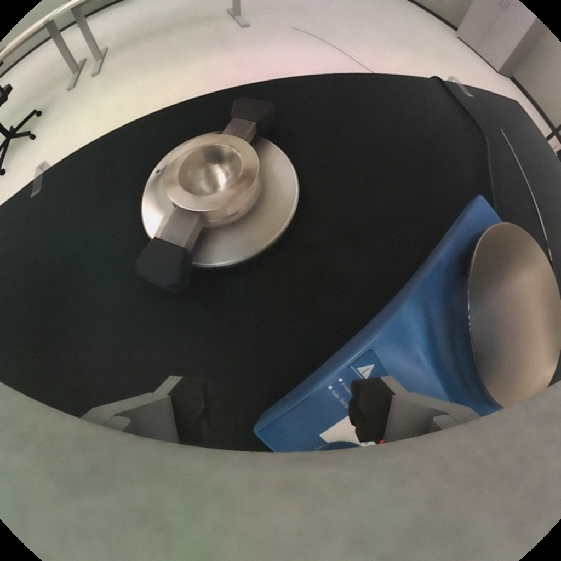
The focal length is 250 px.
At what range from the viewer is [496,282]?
0.121 metres

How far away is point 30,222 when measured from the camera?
202 millimetres

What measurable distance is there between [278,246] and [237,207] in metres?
0.046

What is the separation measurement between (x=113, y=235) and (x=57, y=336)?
117 millimetres

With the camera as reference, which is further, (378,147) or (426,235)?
(378,147)

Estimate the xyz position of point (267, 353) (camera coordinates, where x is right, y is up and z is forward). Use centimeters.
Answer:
(-1.0, -5.5, 18.7)

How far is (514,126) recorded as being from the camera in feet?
0.959

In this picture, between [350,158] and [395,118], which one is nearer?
[350,158]

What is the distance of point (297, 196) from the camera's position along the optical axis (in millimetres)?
205

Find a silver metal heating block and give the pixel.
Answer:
(195, 216)

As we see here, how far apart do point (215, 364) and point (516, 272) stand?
0.772 ft

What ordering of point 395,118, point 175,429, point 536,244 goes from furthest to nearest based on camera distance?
point 395,118, point 536,244, point 175,429

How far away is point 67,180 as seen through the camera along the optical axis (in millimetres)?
215

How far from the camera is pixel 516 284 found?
122 millimetres

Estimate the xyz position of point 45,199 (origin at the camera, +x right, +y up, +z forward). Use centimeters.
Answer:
(-29.5, 10.2, 20.9)

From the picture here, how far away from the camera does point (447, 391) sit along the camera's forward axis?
0.402 feet

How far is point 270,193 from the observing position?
204mm

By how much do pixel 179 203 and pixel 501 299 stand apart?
0.761ft
